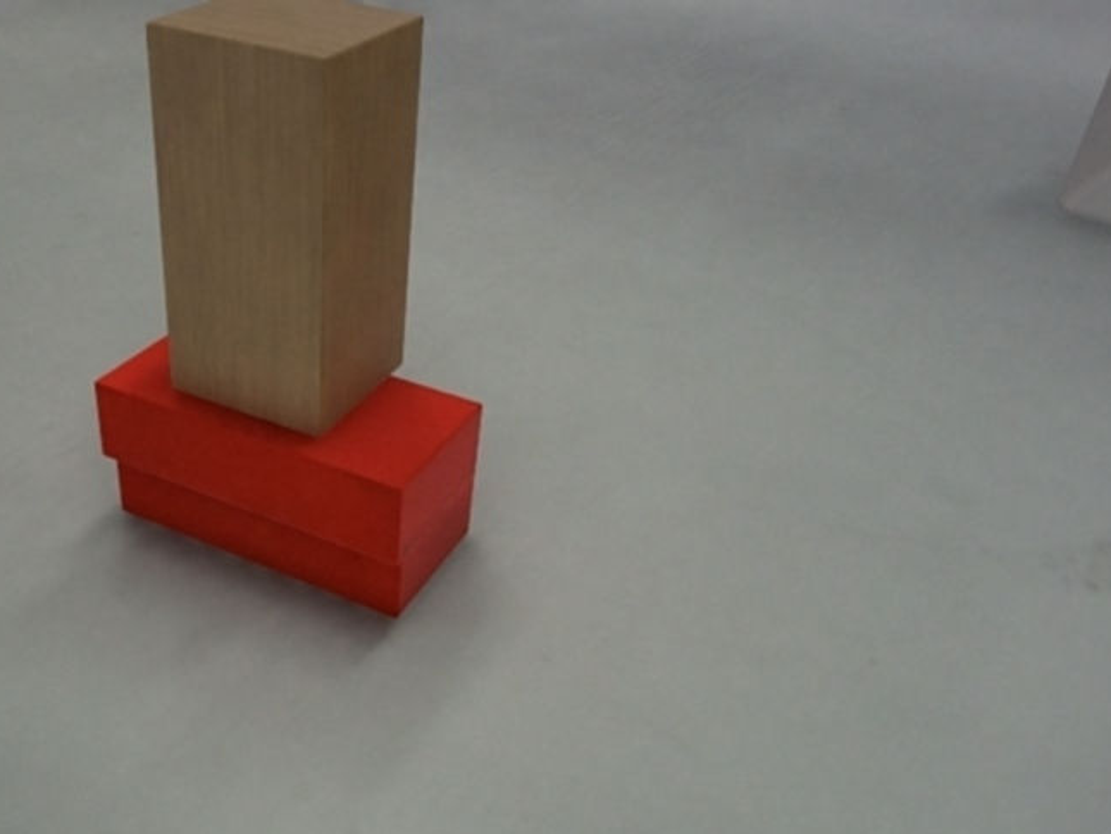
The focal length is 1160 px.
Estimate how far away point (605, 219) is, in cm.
29.6
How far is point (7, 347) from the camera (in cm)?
22.8
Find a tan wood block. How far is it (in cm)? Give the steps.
Position in the image: (317, 326)
Edge pixels: (160, 218), (411, 218)
Apparent size = 411 - 160 = 251 px
Physical size ≈ 3.4 cm
Depth = focal length * physical size / apparent size = 1160 * 3.4 / 251 = 15.7 cm
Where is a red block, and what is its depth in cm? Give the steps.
Position in the image: (353, 500)
Edge pixels: (100, 378), (461, 491)
Apparent size = sqrt((461 - 100)^2 + (491 - 378)^2) = 378 px
Physical size ≈ 5.5 cm
Depth = focal length * physical size / apparent size = 1160 * 5.5 / 378 = 16.9 cm
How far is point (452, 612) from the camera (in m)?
0.171
